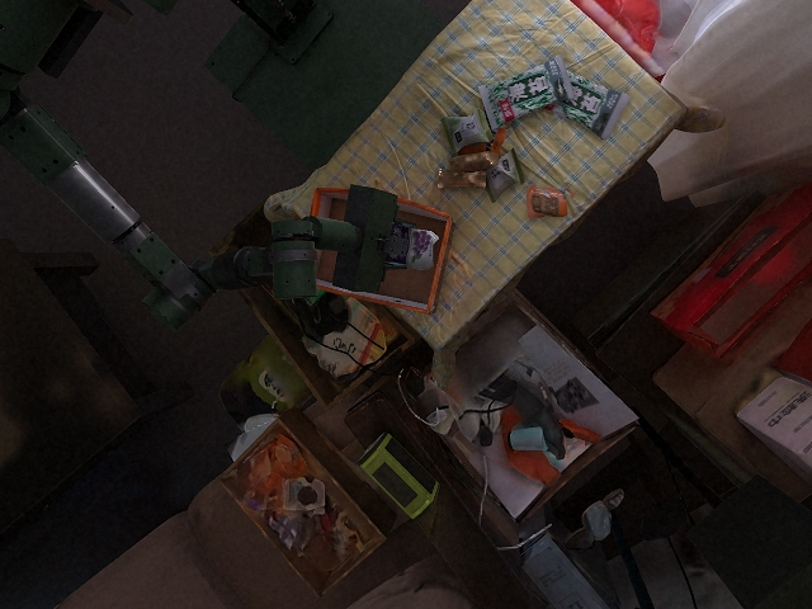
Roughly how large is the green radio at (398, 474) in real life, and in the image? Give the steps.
Actual span ≈ 16.0 cm
Edge pixels: (369, 445), (431, 507)
Span in pixels = √((431 − 369)² + (507 − 445)²) = 88 px
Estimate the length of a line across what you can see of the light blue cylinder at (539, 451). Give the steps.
Actual span ≈ 12.0 cm
Edge pixels: (526, 428), (556, 478)
Span in pixels = √((556 − 526)² + (478 − 428)²) = 58 px
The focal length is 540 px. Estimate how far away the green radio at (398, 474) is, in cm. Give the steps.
Depth = focal length × actual span ÷ span in pixels = 540 × 16.0 ÷ 88 = 98.2 cm
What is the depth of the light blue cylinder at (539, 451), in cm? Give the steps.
Depth = focal length × actual span ÷ span in pixels = 540 × 12.0 ÷ 58 = 111.7 cm
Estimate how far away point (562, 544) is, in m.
1.235
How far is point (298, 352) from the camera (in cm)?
121.3
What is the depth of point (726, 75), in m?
0.820
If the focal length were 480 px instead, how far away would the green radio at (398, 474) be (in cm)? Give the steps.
Depth = focal length × actual span ÷ span in pixels = 480 × 16.0 ÷ 88 = 87.3 cm
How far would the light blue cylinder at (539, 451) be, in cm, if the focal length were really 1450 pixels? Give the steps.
Depth = focal length × actual span ÷ span in pixels = 1450 × 12.0 ÷ 58 = 300.0 cm
